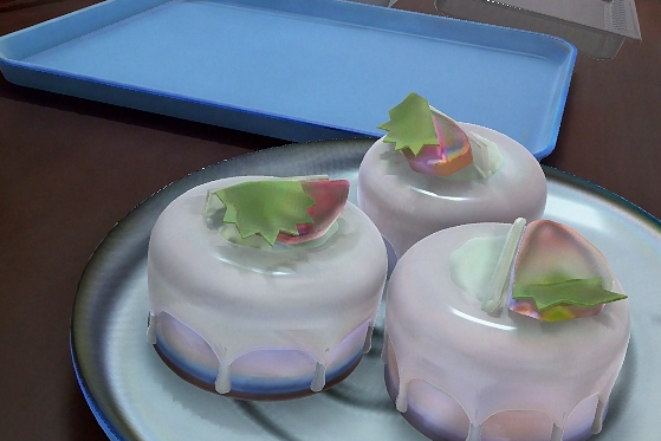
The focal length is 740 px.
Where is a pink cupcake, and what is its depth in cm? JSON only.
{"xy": [251, 263], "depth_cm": 18.7}
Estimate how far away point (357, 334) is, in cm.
20.7
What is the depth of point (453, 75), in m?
0.46
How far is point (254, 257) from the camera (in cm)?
18.9
